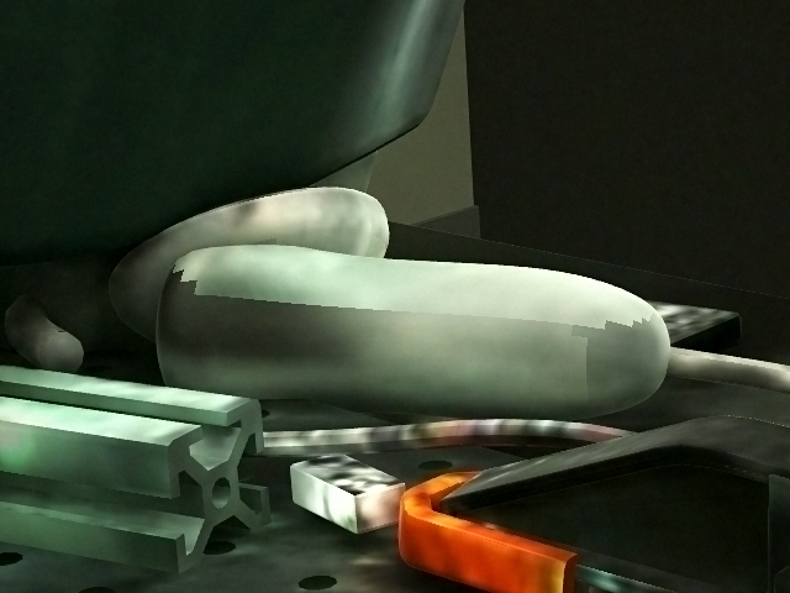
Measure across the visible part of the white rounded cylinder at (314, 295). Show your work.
Physical span ~ 11.4 cm
Edge pixels: (113, 269), (670, 341)
Span in pixels = sqrt((670 - 113)**2 + (341 - 269)**2) = 562 px
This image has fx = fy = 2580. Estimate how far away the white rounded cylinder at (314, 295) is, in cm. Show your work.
Distance = focal length * physical span / span in pixels = 2580 * 11.4 / 562 = 52.3 cm
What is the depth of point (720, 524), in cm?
36.9
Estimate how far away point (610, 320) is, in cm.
48.6
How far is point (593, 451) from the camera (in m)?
0.39
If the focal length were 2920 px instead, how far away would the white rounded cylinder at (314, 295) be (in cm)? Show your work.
Distance = focal length * physical span / span in pixels = 2920 * 11.4 / 562 = 59.2 cm
